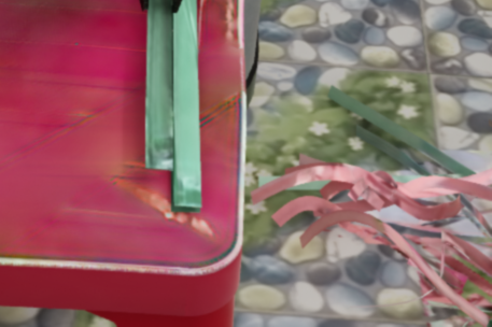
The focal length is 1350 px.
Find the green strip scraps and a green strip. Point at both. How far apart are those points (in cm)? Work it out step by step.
Green strip scraps: pixel (340, 96), depth: about 164.3 cm
Green strip: pixel (184, 45), depth: about 94.2 cm
Offset across the image: about 17.5 cm
Depth offset = 164.3 - 94.2 = 70.1 cm
Distance = sqrt(offset across the image^2 + depth offset^2) = sqrt(17.5^2 + 70.1^2) = 72.3 cm
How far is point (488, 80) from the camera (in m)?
1.701
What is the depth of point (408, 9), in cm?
179.4
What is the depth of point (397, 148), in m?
1.570
